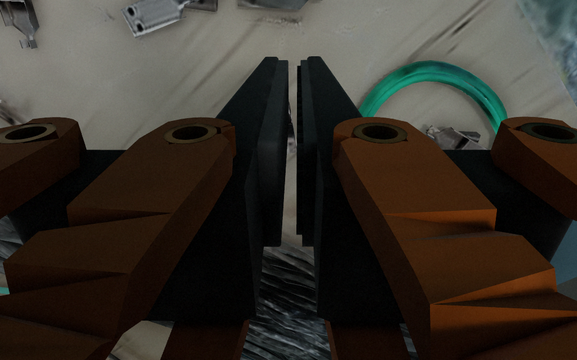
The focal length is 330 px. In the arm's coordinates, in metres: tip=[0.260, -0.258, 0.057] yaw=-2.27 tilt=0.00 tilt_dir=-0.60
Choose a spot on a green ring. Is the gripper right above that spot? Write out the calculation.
Green ring: pixel (430, 71)
Going straight down, the gripper lands at: (294, 59)
Error right in the picture ≈ 0.062 m
Error up in the picture ≈ -0.004 m
Picture right, in the arm's axes = (cos(yaw), sin(yaw)) = (cos(-2.27), sin(-2.27)) = (-0.644, -0.765)
Picture up, in the arm's axes = (-sin(yaw), cos(yaw)) = (0.765, -0.644)
Move = error right × picture right + error up × picture up = 0.062 × (-0.644, -0.765) + (-0.004) × (0.765, -0.644) = (-0.043, -0.045) m
New position = tip + move = (0.260, -0.258) + (-0.043, -0.045) = (0.217, -0.303) m
Length of the move = √((-0.043)² + (-0.045)²) = 0.062 m
Lined up (within 0.02 m)? 0.062 ≥ 0.02, so no
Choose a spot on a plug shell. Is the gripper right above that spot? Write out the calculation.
Plug shell: pixel (27, 19)
Going straight down, the gripper lands at: (294, 59)
Error right in the picture ≈ -0.119 m
Error up in the picture ≈ 0.017 m
Picture right, in the arm's axes = (cos(yaw), sin(yaw)) = (cos(-2.27), sin(-2.27)) = (-0.644, -0.765)
Picture up, in the arm's axes = (-sin(yaw), cos(yaw)) = (0.765, -0.644)
Move = error right × picture right + error up × picture up = -0.119 × (-0.644, -0.765) + 0.017 × (0.765, -0.644) = (0.090, 0.080) m
New position = tip + move = (0.260, -0.258) + (0.090, 0.080) = (0.350, -0.178) m
Length of the move = √(0.090² + 0.080²) = 0.120 m
Lined up (within 0.02 m)? 0.120 ≥ 0.02, so no
